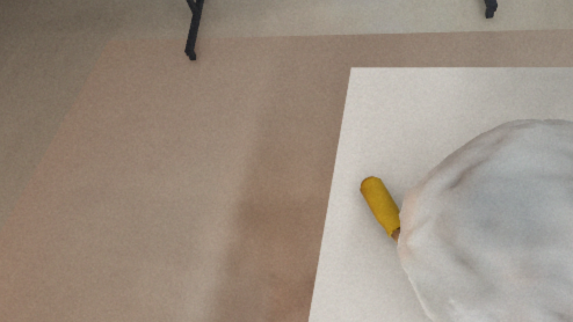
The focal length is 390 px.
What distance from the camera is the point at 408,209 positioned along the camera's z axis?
0.337 meters

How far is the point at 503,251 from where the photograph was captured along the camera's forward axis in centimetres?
26.0

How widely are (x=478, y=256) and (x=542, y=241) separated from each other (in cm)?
4.0

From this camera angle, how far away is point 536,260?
25.2cm

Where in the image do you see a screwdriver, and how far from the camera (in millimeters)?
(378, 190), 436 millimeters

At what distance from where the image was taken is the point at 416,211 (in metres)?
0.326

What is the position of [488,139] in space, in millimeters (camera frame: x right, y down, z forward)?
(180, -16, 327)

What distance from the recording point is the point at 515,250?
257 mm

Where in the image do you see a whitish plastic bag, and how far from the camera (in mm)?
(539,279), 248 mm

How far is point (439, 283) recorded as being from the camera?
29.5cm

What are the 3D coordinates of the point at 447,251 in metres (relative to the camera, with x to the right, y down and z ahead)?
(0.130, 0.070, 0.289)

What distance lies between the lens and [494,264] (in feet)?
0.853

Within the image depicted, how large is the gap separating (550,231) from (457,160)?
0.088m

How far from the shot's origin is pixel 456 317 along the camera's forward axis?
284mm
